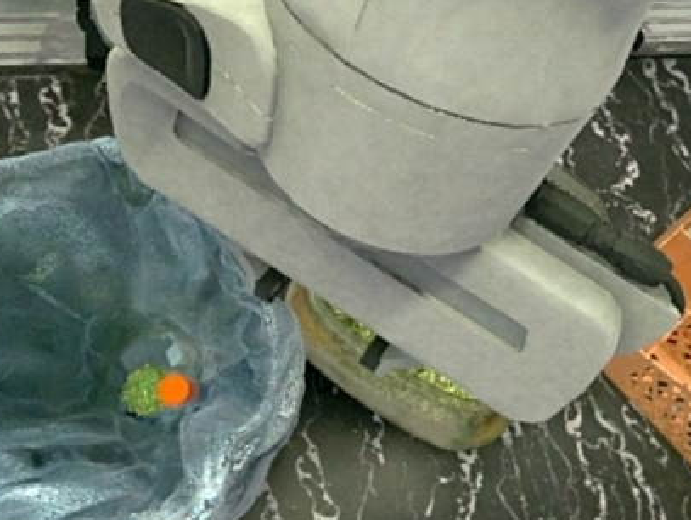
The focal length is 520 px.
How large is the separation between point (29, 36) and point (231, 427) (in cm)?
70.3

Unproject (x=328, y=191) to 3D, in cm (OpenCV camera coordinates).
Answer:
(-0.3, -1.6, 12.9)

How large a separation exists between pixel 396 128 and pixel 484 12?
0.027 meters

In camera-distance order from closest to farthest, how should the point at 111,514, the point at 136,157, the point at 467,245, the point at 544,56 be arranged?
the point at 544,56
the point at 467,245
the point at 136,157
the point at 111,514

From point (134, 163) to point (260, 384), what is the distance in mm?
139

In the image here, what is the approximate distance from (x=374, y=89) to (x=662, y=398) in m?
0.556

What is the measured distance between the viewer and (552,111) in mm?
104

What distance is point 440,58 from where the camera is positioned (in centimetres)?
9.5

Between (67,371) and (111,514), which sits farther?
(67,371)

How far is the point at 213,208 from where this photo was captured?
0.684 feet

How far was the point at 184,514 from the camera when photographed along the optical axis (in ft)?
0.849

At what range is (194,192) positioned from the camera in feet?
0.684

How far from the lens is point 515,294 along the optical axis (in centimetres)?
15.3

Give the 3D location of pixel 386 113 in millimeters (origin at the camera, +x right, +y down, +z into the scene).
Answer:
(9, -29, 106)

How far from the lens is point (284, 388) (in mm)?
295

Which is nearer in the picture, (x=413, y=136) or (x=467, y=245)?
(x=413, y=136)

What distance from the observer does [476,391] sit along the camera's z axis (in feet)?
0.642

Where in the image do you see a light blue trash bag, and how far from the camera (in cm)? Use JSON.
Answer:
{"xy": [17, 330], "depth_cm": 40.2}
